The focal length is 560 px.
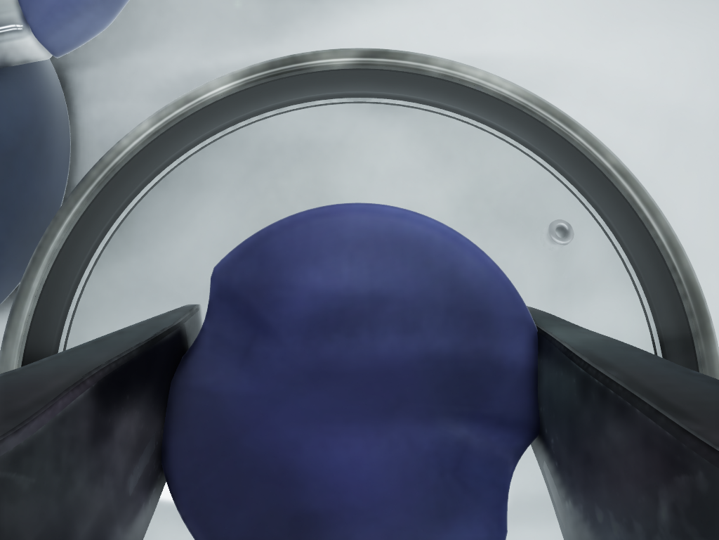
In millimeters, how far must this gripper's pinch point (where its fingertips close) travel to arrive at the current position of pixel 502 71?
154

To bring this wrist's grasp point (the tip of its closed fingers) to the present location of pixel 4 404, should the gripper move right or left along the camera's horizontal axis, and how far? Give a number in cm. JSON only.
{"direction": "left", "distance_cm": 3.6}

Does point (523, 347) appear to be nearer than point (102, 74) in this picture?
Yes

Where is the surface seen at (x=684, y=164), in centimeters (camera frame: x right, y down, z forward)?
(12.4, -4.0, 21.5)

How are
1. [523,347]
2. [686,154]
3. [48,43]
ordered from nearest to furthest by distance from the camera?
[523,347]
[48,43]
[686,154]

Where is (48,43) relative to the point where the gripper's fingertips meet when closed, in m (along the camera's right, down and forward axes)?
(-0.083, -0.073, 0.044)

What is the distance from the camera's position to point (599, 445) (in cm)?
6.7

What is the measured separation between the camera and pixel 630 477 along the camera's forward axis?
6.2cm

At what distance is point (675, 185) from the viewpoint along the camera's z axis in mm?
213

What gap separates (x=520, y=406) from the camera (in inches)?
3.46

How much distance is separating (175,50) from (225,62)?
20 millimetres

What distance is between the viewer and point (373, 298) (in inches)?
3.70

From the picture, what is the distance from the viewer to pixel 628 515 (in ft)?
0.204

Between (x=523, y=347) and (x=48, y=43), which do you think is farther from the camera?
(x=48, y=43)

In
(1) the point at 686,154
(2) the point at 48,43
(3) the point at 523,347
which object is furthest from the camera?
(1) the point at 686,154

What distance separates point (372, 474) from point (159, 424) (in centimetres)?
3.4

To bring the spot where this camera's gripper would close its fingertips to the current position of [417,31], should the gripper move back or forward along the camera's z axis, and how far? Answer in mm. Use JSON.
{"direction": "forward", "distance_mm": 114}

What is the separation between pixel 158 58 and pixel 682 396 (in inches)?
8.53

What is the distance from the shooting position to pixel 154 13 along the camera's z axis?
222mm

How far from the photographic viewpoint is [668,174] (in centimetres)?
21.4

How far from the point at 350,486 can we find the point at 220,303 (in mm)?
36

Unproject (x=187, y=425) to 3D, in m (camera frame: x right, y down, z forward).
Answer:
(-0.027, 0.024, 0.087)

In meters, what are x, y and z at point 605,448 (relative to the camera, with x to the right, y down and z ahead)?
(0.029, 0.021, 0.066)

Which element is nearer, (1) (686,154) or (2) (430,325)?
(2) (430,325)

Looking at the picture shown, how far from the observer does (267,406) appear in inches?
3.62

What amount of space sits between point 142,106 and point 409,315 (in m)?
0.168

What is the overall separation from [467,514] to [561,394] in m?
0.025
